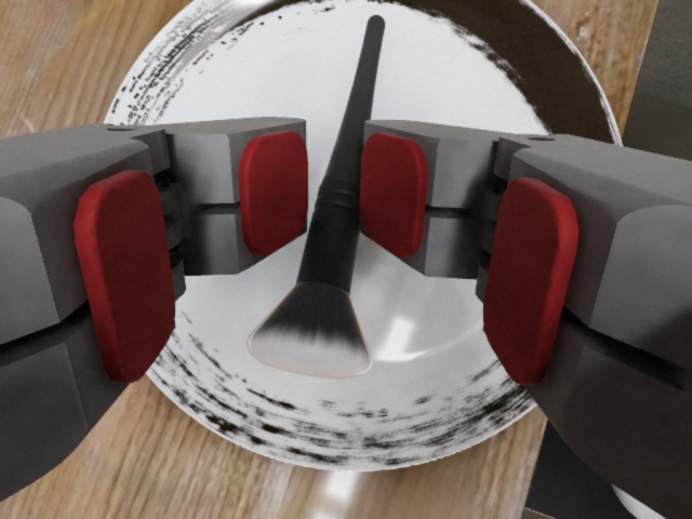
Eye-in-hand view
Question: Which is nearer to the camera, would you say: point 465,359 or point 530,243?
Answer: point 530,243

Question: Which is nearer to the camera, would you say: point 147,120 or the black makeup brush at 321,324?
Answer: black makeup brush at 321,324

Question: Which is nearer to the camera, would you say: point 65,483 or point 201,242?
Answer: point 201,242

